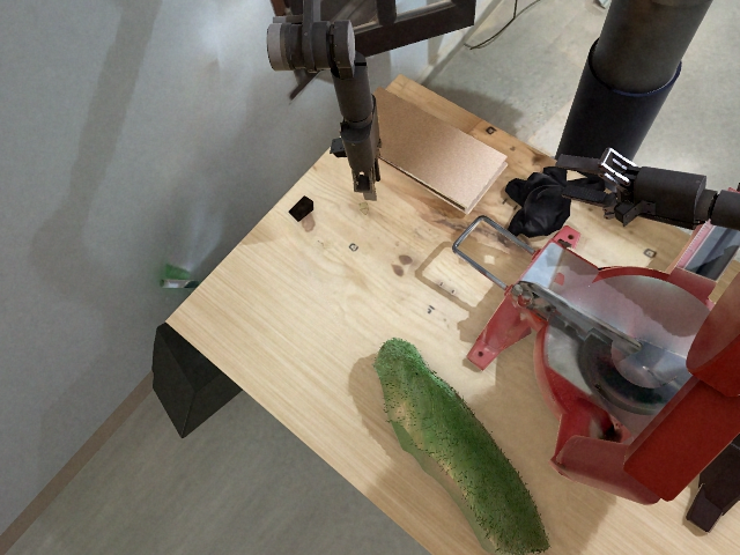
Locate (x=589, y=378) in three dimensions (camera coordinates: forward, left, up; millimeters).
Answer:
(855, -320, -148)

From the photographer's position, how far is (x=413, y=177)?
1.097 meters

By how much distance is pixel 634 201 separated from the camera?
836mm

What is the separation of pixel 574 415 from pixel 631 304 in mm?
196

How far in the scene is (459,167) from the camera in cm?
107.4

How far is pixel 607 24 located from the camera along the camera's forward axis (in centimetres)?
108.8

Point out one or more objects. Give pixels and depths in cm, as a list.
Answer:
- red mitre saw (628,377): 85.0 cm

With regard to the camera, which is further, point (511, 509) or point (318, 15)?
point (511, 509)

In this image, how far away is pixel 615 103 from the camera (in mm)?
1178

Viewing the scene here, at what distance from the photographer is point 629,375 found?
0.851m

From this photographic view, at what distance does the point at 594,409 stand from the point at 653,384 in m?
0.102

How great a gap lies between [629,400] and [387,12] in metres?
1.094

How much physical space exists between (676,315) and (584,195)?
0.225m

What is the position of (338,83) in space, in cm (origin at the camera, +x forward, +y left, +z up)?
(76.7, 4.2, 25.3)

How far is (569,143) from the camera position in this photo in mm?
1390

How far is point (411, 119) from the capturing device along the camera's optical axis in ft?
3.692

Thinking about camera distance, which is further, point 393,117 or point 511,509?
point 393,117

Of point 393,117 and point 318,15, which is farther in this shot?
point 393,117
